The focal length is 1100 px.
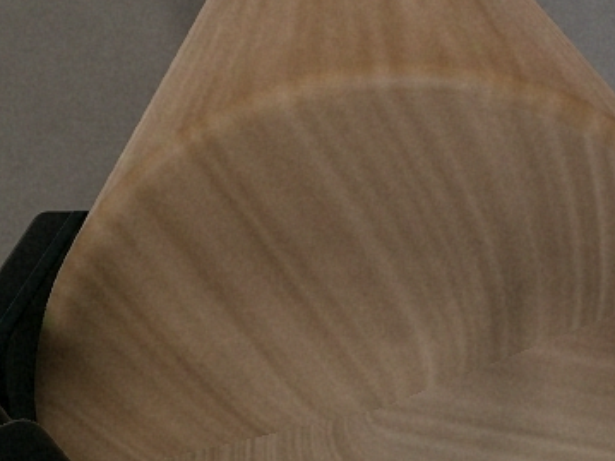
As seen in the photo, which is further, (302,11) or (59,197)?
(59,197)

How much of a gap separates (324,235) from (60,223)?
0.140 feet

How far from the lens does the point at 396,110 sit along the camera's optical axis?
10.9 cm

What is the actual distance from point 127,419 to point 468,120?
0.163 feet

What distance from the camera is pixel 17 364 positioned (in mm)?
119

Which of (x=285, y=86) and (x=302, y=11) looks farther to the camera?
(x=302, y=11)

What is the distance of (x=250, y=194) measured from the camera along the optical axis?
0.11m

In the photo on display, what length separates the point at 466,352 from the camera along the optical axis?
0.12 m

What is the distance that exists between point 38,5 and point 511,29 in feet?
0.53

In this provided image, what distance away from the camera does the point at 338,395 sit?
122 millimetres

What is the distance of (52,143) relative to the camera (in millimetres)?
280

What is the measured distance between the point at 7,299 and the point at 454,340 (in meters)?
0.05

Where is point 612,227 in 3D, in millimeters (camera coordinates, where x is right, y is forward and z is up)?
(32, 113, 0)

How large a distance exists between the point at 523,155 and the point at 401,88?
0.047 ft

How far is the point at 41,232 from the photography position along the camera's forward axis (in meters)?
0.14

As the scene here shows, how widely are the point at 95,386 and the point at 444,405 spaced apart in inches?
1.49

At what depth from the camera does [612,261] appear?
11.5 cm

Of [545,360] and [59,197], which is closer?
[545,360]

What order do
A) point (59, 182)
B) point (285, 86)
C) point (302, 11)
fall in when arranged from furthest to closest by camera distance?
point (59, 182)
point (302, 11)
point (285, 86)

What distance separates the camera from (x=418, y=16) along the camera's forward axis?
0.420 ft

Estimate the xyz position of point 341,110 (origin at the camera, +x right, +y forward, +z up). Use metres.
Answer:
(0.003, 0.109, 0.012)

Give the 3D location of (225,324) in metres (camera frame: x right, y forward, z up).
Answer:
(-0.009, 0.119, -0.010)

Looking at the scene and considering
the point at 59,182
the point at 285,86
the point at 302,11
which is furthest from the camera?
the point at 59,182
